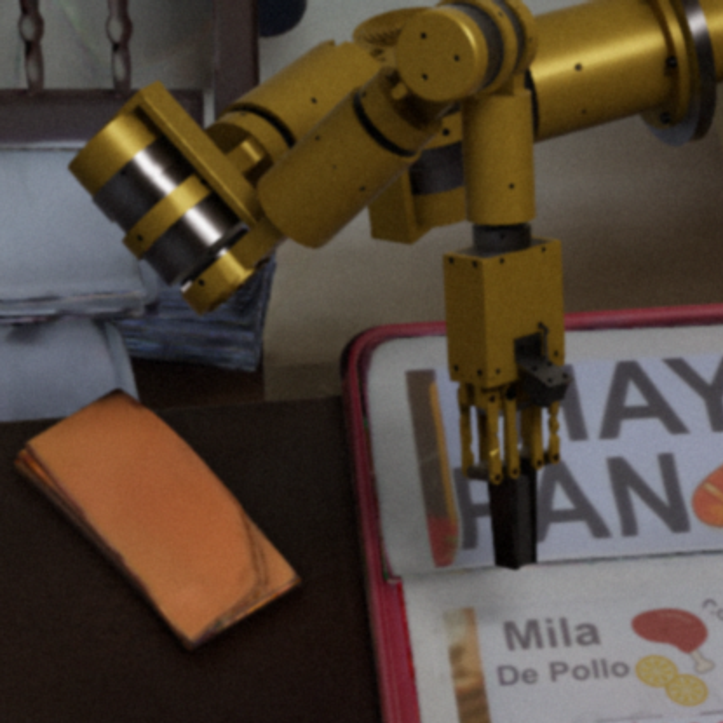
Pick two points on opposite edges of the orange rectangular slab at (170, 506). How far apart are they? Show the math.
True size ≈ 11.1 cm
Edges: (110, 564), (210, 468)
Apparent size = sqrt((210 - 110)^2 + (564 - 468)^2) = 139 px
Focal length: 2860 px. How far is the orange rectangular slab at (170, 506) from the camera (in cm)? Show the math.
Distance = focal length * true size / apparent size = 2860 * 11.1 / 139 = 228.4 cm
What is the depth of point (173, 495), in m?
2.23
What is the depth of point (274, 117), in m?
2.14
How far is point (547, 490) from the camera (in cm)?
228.2
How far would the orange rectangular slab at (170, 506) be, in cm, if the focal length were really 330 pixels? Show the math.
Distance = focal length * true size / apparent size = 330 * 11.1 / 139 = 26.4 cm
